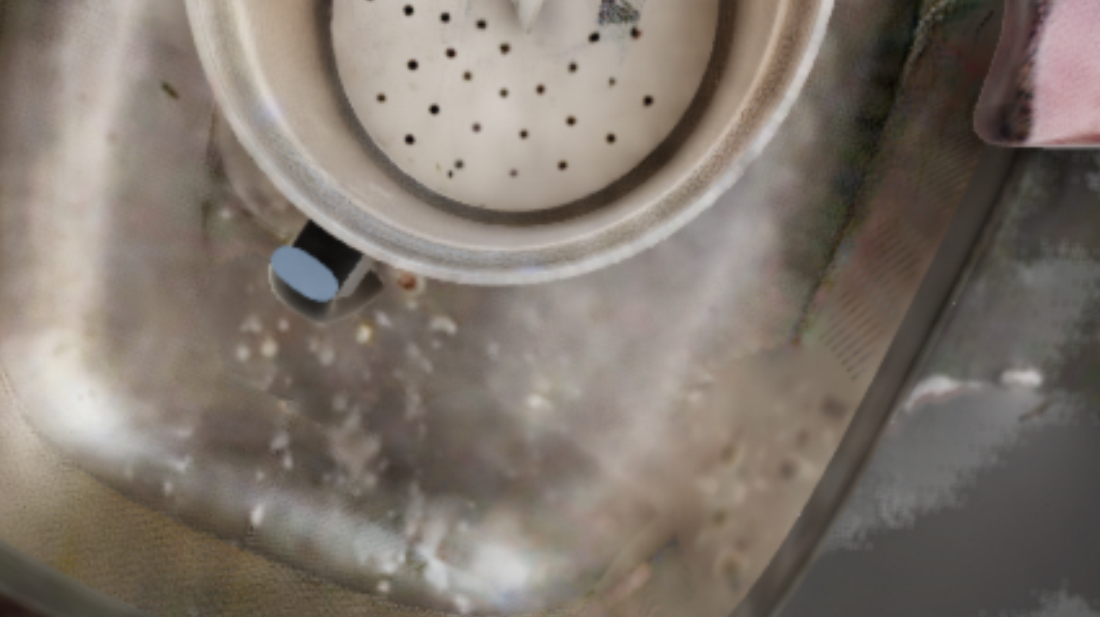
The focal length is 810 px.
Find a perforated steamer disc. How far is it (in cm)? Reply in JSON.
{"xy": [453, 34], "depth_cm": 25.1}
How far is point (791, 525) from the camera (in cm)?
25.4
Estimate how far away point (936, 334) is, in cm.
21.8
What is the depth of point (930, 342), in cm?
21.9
